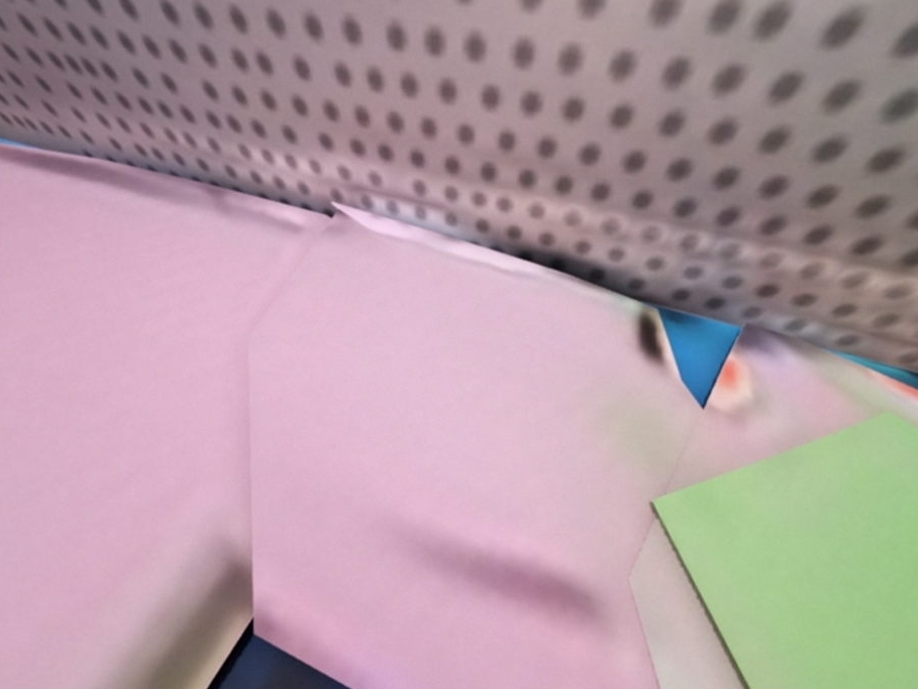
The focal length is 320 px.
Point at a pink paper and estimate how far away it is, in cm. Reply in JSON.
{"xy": [437, 500], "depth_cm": 6.8}
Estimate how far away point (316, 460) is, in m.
0.071
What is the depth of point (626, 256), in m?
0.104
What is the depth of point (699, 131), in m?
0.077
